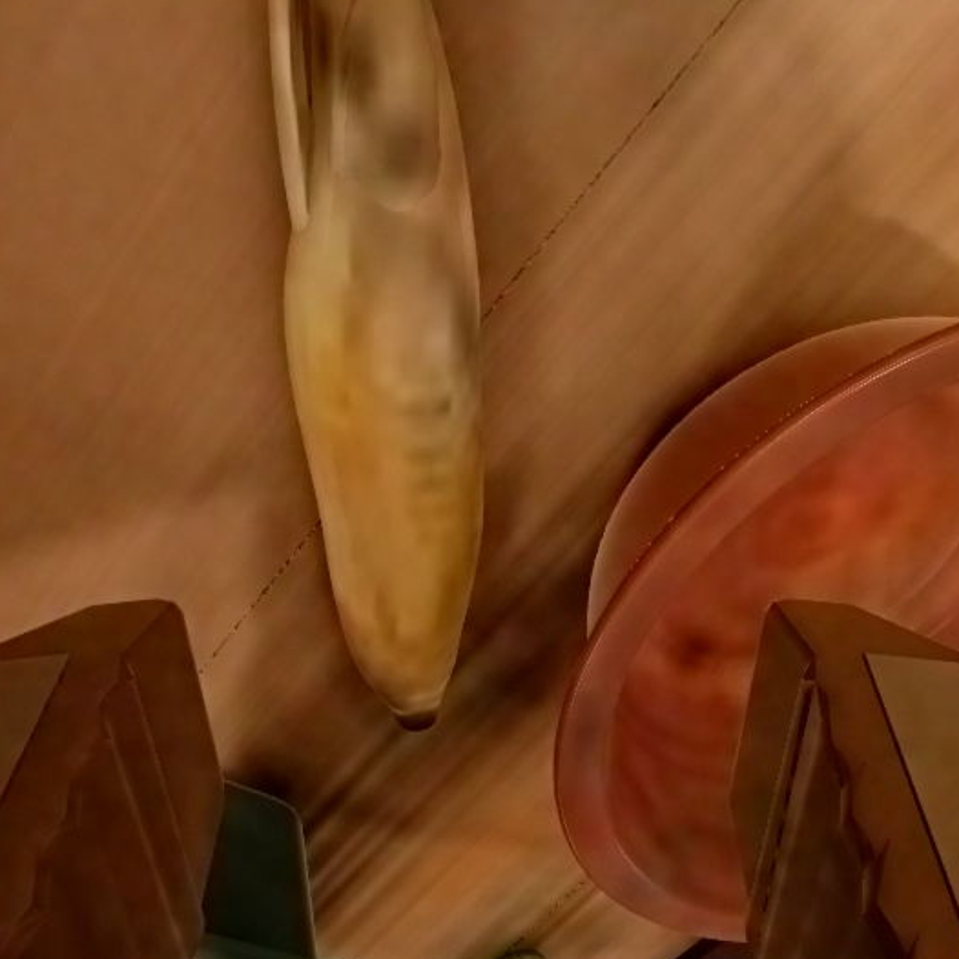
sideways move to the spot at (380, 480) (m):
left: 0.02
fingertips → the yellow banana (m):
0.09
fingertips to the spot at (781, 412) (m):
0.11
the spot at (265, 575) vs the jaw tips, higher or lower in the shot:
higher
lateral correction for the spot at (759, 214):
right
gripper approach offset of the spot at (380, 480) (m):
0.09
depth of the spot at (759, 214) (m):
0.20
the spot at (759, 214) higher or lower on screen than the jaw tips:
higher
